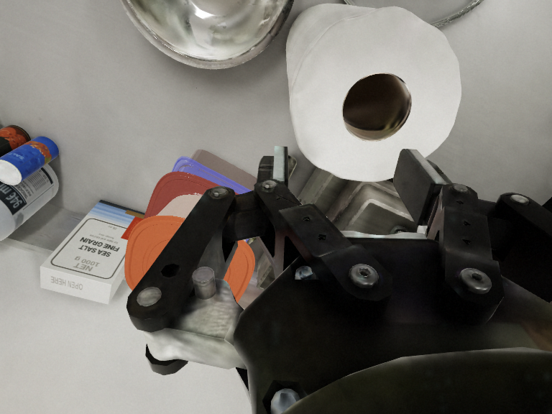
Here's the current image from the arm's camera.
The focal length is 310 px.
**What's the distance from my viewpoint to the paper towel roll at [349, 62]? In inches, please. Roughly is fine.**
7 in, roughly.

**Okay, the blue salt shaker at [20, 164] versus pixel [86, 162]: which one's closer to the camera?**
The blue salt shaker at [20, 164] is the nearer one.

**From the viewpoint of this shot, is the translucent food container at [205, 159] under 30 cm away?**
nope

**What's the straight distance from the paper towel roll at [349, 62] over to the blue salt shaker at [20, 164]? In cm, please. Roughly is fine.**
Roughly 49 cm.

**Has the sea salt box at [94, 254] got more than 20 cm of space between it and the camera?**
yep

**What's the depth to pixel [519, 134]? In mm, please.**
I'd estimate 487 mm.

